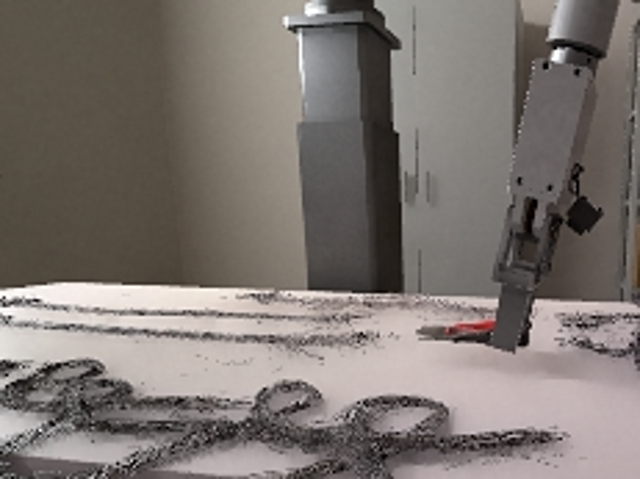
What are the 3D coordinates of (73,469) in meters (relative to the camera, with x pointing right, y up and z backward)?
(-0.115, -0.123, -0.316)

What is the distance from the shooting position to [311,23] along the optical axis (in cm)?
97.2

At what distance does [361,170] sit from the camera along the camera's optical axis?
945mm

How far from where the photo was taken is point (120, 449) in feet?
1.05

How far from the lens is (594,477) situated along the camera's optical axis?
21.0 cm

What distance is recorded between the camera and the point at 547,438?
0.820 feet

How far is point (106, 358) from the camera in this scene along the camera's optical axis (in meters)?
0.54

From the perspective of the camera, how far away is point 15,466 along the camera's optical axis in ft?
1.10

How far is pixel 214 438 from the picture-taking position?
31.5 centimetres

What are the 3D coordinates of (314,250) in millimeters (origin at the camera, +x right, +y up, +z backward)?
(16, -29, -998)

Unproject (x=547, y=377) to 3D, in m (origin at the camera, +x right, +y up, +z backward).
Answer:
(0.177, -0.107, -0.367)

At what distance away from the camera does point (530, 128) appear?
0.36 metres
